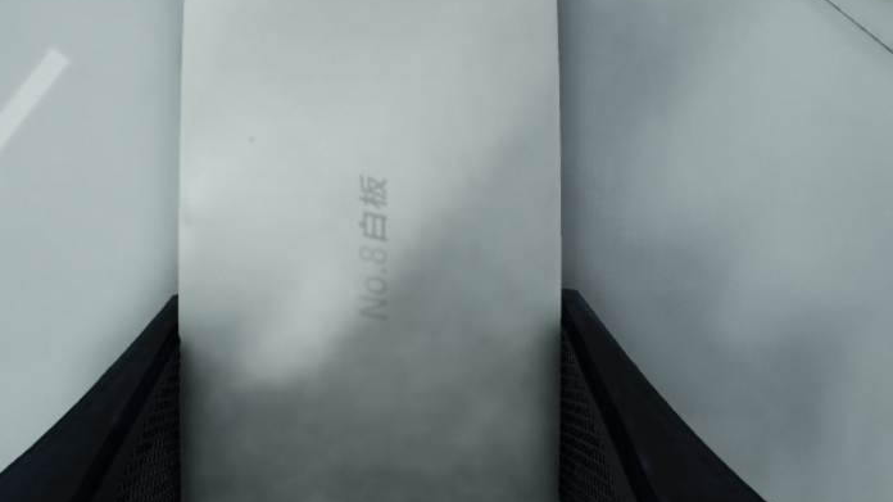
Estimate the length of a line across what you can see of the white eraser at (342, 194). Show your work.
Physical size ≈ 5.9 cm
Opposite edges: (179, 194), (560, 194)
Apparent size = 560 - 179 = 381 px
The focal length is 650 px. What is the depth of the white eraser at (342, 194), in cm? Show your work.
Distance from the camera = focal length * physical size / apparent size = 650 * 5.9 / 381 = 10.1 cm
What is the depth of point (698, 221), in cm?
13.2
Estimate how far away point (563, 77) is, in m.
0.132
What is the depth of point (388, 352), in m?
0.099
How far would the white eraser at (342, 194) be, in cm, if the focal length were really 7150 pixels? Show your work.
Distance from the camera = focal length * physical size / apparent size = 7150 * 5.9 / 381 = 110.7 cm
